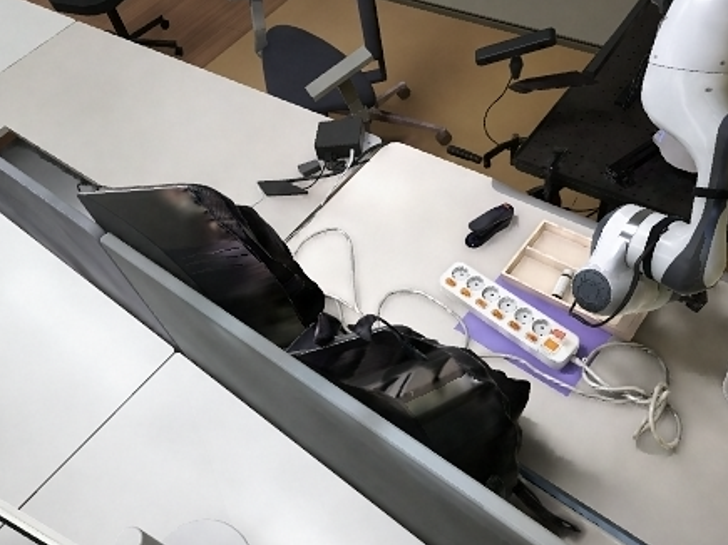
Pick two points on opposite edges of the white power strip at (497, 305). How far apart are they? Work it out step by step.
True span: about 33.9 cm
Opposite edges: (447, 270), (583, 365)
Apparent span = sqrt((583 - 447)^2 + (365 - 270)^2) = 166 px
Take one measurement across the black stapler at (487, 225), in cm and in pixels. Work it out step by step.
True span: about 13.1 cm
Opposite edges: (465, 240), (513, 208)
Apparent span = sqrt((513 - 465)^2 + (240 - 208)^2) = 58 px
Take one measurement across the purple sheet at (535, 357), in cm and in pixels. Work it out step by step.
True span: about 24.6 cm
Opposite edges: (465, 323), (578, 379)
Apparent span = sqrt((578 - 465)^2 + (379 - 323)^2) = 126 px
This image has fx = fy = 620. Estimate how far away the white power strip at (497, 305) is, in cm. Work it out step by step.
Depth = focal length * true span / apparent span = 620 * 33.9 / 166 = 126.6 cm
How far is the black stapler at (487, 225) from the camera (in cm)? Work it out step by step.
Depth = focal length * true span / apparent span = 620 * 13.1 / 58 = 140.0 cm
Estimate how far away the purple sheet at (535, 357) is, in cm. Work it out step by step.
Depth = focal length * true span / apparent span = 620 * 24.6 / 126 = 121.0 cm
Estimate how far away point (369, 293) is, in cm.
143.3
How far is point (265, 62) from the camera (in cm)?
265.3
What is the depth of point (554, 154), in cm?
147.6
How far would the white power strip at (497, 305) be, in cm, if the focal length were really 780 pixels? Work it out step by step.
Depth = focal length * true span / apparent span = 780 * 33.9 / 166 = 159.3 cm
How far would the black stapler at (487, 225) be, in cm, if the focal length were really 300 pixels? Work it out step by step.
Depth = focal length * true span / apparent span = 300 * 13.1 / 58 = 67.8 cm
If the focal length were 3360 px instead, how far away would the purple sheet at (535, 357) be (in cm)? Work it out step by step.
Depth = focal length * true span / apparent span = 3360 * 24.6 / 126 = 656.0 cm
